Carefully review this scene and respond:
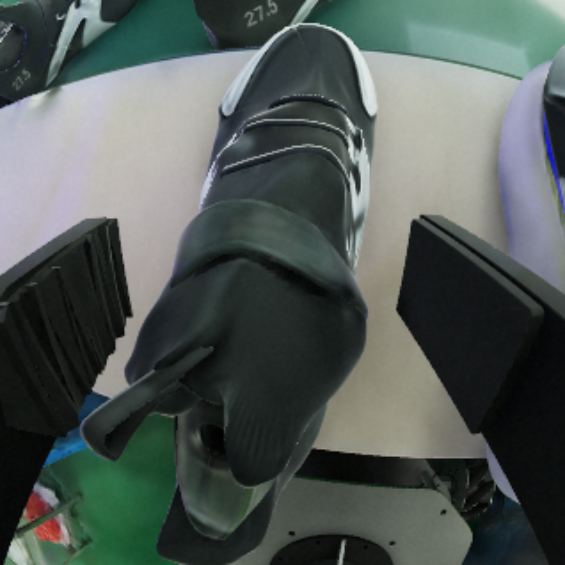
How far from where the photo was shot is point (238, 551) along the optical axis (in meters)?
0.08

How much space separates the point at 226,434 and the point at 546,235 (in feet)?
0.51

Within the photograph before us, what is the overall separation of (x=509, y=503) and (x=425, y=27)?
36.06 inches

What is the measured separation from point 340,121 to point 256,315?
0.08 metres

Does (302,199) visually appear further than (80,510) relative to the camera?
No

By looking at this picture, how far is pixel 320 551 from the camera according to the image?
45.6 centimetres

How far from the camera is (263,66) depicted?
0.445 ft

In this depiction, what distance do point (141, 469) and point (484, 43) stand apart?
48.33 inches

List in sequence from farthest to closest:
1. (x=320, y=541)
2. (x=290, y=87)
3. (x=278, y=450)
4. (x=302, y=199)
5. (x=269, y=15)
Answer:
(x=320, y=541) > (x=269, y=15) > (x=290, y=87) > (x=302, y=199) > (x=278, y=450)

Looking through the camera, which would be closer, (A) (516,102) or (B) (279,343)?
(B) (279,343)

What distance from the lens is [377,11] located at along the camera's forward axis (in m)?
0.21

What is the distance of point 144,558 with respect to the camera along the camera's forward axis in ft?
2.79

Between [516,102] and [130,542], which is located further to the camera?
[130,542]

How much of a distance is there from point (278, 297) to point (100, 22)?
15.51 inches

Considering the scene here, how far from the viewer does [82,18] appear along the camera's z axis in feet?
0.76

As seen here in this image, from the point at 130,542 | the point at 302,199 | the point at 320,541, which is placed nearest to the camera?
the point at 302,199

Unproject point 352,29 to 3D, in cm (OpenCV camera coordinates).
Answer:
(6.0, -21.0, 21.3)

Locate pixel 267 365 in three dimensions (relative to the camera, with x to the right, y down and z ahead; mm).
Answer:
(-3, 17, 64)

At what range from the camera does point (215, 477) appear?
0.257 feet

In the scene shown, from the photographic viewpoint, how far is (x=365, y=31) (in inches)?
8.30

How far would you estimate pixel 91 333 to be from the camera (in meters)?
0.06

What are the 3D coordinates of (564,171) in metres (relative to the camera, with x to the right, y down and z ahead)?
(0.125, -0.048, 0.102)

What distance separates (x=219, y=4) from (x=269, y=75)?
4.05 inches
